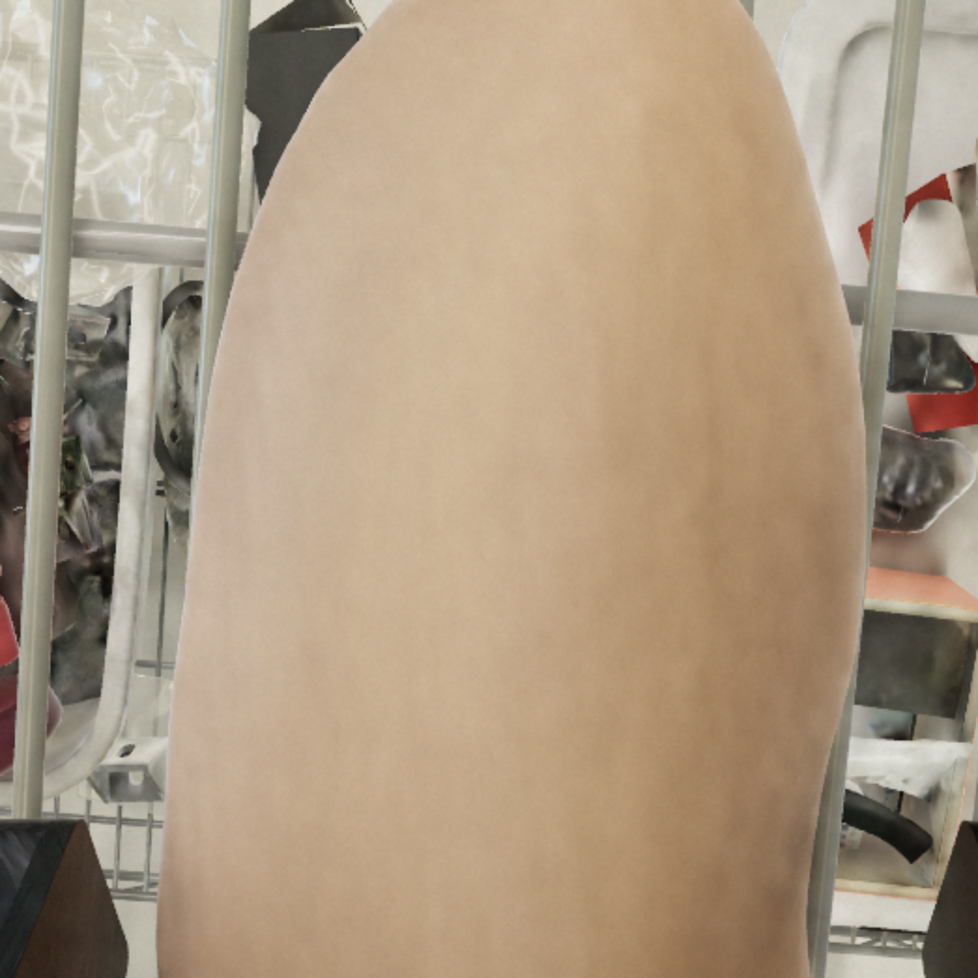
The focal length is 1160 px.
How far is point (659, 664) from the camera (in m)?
0.090
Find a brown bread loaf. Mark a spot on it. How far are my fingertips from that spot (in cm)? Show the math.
Where the fingertips would meet: pixel (525, 801), depth ≈ 11.3 cm
Brown bread loaf: pixel (595, 264), depth ≈ 8.6 cm
Ahead = object depth - fingertip depth = 8.6 - 11.3 = -2.7 cm
Right of the fingertips ≈ 0.5 cm
Down from the fingertips ≈ -4.8 cm
Distance = √(ahead² + right² + down²) = √((-2.7)² + 0.5² + (-4.8)²) = 5.5 cm
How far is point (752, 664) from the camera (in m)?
0.094
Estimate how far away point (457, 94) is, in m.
0.088
